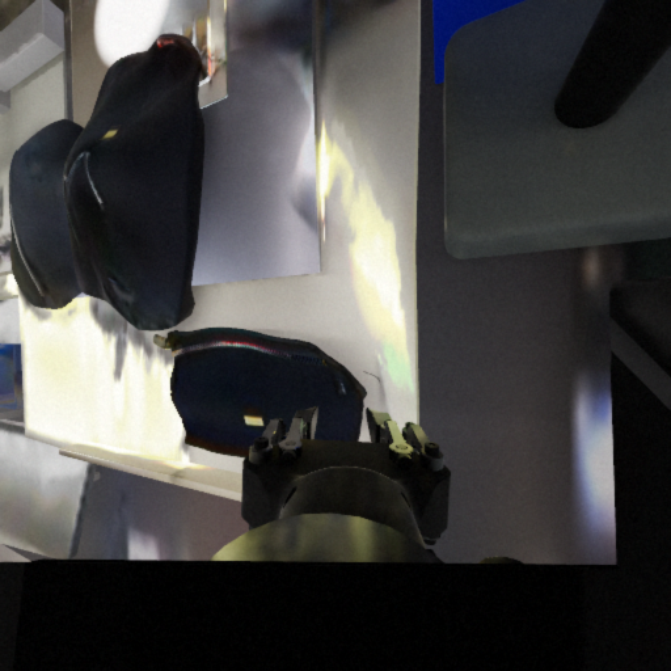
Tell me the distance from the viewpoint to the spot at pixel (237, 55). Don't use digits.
Thirty-three centimetres.
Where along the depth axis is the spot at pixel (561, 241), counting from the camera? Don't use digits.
Seventy-one centimetres.
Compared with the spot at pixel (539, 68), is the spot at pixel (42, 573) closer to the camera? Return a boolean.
True
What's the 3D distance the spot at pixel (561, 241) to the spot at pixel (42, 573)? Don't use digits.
Ninety-six centimetres.
